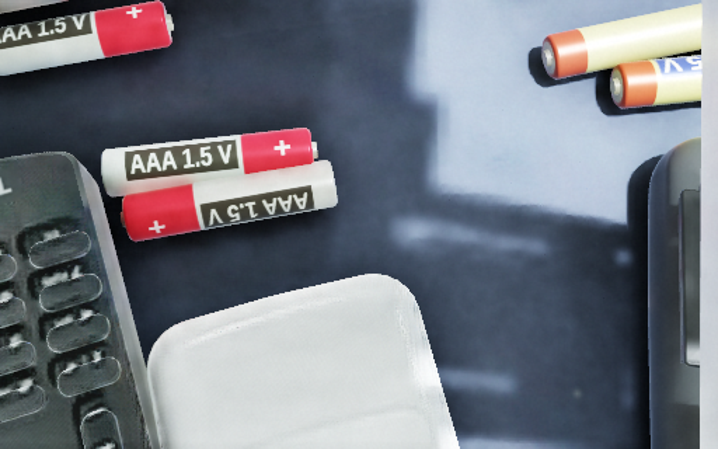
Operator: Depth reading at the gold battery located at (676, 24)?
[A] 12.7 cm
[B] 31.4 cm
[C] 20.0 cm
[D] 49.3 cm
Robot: [C] 20.0 cm
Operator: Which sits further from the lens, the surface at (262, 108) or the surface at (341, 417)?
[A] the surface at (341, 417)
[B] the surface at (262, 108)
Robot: [B] the surface at (262, 108)
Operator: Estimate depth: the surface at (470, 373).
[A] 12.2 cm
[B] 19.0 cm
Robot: [B] 19.0 cm
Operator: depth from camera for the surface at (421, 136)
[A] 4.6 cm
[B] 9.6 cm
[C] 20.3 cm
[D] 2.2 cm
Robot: [C] 20.3 cm
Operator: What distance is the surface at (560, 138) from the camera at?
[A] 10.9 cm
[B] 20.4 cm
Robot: [B] 20.4 cm
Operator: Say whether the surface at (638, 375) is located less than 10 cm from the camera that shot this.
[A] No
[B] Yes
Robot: [A] No
